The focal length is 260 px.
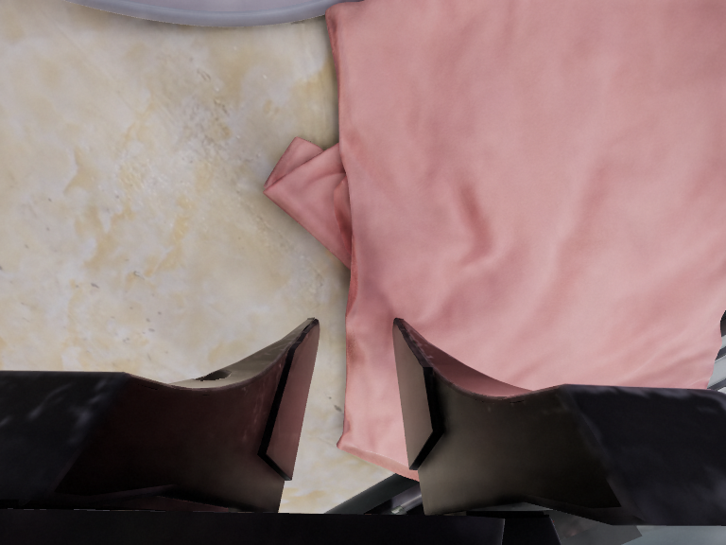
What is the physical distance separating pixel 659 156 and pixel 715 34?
2.00 inches

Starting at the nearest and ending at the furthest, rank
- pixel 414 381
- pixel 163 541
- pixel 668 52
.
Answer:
pixel 163 541
pixel 414 381
pixel 668 52

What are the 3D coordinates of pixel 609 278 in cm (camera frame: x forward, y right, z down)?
(14.1, 13.3, 0.3)

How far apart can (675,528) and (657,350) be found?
0.267 metres

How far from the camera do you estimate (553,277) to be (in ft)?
0.466

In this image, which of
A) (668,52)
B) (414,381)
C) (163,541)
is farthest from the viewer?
(668,52)

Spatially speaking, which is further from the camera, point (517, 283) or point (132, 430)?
point (517, 283)

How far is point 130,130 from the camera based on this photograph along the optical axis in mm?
140

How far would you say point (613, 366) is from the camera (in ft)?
0.528

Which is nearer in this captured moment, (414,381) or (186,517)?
(186,517)

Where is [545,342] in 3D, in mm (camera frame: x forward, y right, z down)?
(151, 106, 40)

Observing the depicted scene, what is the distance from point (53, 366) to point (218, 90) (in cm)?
22.3

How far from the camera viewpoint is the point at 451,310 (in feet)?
0.486

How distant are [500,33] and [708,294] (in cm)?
18.5

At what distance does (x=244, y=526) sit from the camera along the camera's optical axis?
20 mm

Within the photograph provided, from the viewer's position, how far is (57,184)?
0.148 meters

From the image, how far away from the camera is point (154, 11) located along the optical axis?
114 millimetres

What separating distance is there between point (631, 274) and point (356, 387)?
0.562ft

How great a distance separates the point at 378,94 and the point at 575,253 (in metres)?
0.128

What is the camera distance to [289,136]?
0.468ft

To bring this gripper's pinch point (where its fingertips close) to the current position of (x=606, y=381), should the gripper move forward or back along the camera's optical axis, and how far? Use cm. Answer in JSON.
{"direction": "forward", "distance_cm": 2.7}

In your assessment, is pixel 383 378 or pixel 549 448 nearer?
pixel 549 448

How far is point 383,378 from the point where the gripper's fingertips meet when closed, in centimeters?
5.4

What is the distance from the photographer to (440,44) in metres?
0.119

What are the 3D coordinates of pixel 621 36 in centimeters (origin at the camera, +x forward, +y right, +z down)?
(11.3, 11.2, -10.2)

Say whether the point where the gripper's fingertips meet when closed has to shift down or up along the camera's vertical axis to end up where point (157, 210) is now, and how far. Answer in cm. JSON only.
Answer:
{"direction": "up", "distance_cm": 5.9}

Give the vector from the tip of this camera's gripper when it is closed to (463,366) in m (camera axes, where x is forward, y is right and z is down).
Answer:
(-0.057, 0.035, 0.007)
